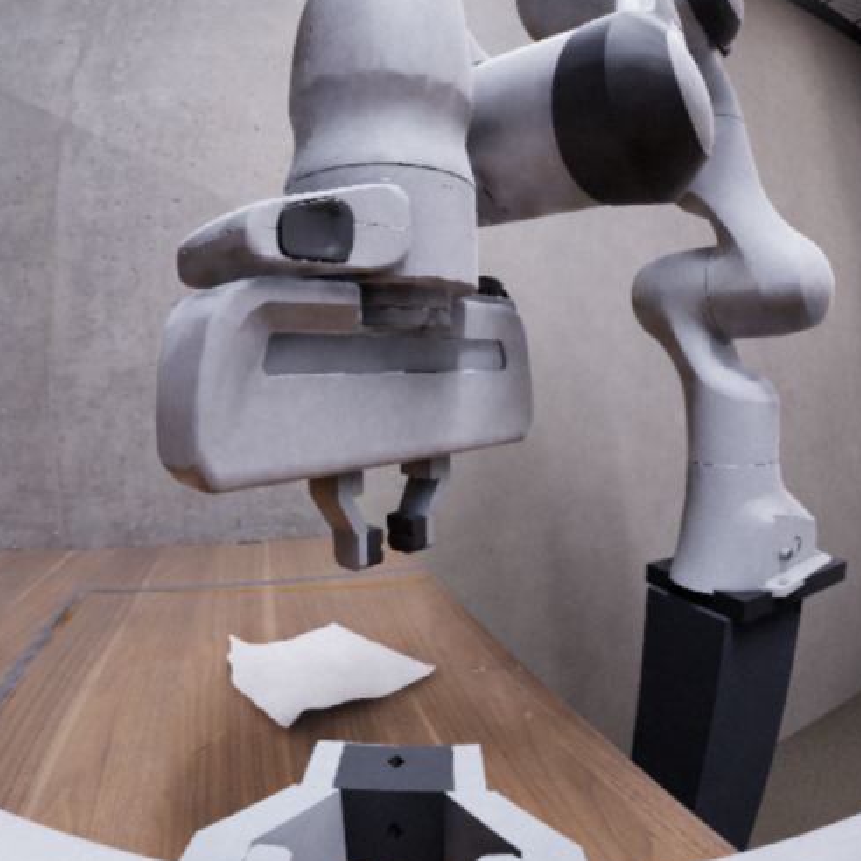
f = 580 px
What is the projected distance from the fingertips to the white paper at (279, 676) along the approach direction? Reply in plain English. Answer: Roughly 37.5 cm ahead of the tips.
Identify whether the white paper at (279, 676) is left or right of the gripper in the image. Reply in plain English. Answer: Left, no doubt.
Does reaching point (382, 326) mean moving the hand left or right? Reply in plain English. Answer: Going by the photo, left.
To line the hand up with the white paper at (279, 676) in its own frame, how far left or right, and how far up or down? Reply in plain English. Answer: It's 13.2 cm left and 16.0 cm down.
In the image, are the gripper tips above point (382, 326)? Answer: No.
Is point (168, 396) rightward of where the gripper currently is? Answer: No.
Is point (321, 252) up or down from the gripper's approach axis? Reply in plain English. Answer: It's up in the gripper's frame.
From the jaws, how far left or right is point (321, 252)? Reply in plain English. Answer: Best guess: 3.3 cm left.
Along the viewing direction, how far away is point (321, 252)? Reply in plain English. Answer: I'd estimate 19.2 cm.
